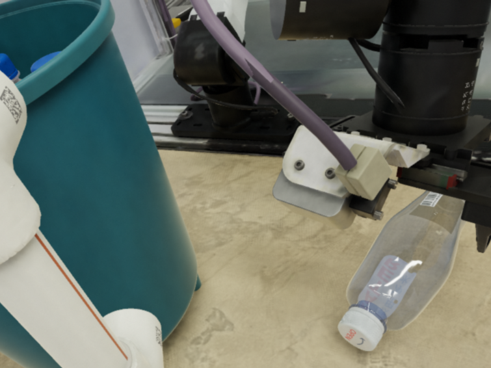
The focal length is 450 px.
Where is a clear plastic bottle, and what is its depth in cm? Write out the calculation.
Location: (415, 257)
Edge pixels: (377, 236), (445, 281)
Apparent span = sqrt((445 - 377)^2 + (281 - 236)^2) = 82 px
Real span: about 6.4 cm
Depth = focal length * real span / apparent span = 450 * 6.4 / 82 = 35.1 cm
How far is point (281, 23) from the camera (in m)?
0.242
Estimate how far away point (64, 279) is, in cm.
16.6
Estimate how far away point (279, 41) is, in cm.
82.1
